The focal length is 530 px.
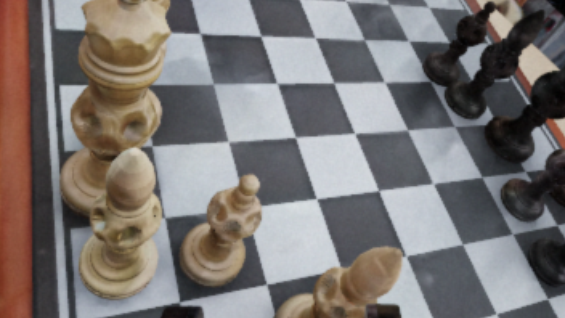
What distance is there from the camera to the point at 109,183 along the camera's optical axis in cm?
17.4

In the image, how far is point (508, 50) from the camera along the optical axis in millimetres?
315

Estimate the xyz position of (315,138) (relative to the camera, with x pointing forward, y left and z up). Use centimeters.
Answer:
(30.6, -1.9, 1.2)

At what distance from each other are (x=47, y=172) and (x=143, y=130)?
6.9 centimetres

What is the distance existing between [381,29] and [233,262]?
224 mm

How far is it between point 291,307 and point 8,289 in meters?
0.111

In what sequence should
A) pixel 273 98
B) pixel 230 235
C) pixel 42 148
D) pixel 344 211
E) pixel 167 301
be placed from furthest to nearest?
pixel 273 98
pixel 344 211
pixel 42 148
pixel 167 301
pixel 230 235

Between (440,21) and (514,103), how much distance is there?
0.292 ft

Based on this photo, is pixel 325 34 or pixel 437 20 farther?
pixel 437 20

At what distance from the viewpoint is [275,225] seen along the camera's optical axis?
26.8 cm

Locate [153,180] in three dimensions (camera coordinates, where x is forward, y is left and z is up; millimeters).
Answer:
(178, 42, -7)

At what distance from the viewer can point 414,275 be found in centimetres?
27.6

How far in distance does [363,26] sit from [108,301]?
25.2cm

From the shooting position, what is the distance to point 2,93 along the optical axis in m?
0.264

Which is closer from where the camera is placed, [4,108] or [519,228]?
[4,108]

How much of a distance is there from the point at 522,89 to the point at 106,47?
1.100 ft

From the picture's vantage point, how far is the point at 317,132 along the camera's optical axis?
309mm

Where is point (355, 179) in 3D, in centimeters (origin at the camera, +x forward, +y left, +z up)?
(29.9, -4.2, -1.1)

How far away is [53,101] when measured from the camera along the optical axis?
0.880 ft

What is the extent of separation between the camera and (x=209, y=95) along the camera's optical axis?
300 mm

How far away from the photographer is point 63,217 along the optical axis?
0.239 m

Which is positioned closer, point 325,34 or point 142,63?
point 142,63

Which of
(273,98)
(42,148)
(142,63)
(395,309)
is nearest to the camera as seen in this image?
(395,309)
